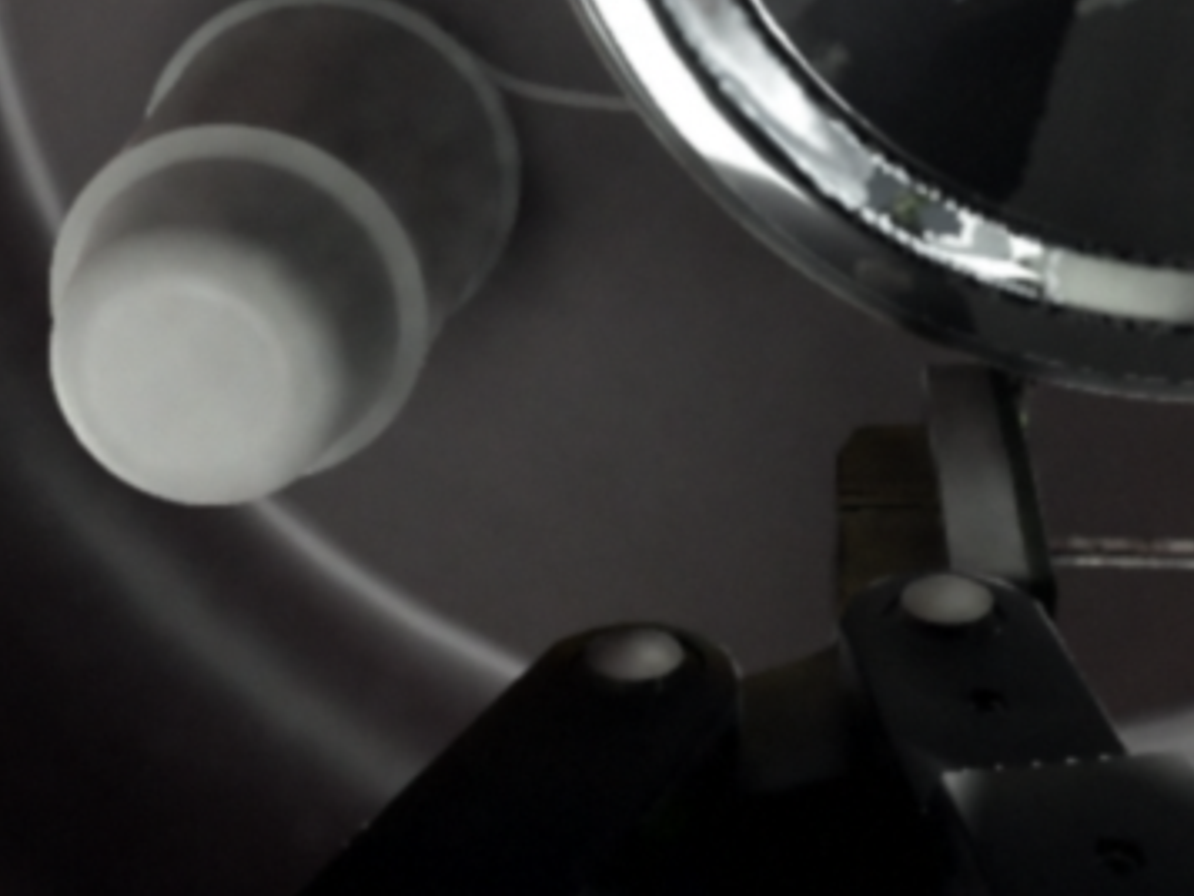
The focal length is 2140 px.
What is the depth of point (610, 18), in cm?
14.0
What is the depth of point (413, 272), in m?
0.214
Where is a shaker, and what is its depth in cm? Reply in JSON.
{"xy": [309, 265], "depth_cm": 19.9}
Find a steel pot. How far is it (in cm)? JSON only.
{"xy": [1182, 553], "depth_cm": 15.1}
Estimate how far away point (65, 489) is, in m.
0.274
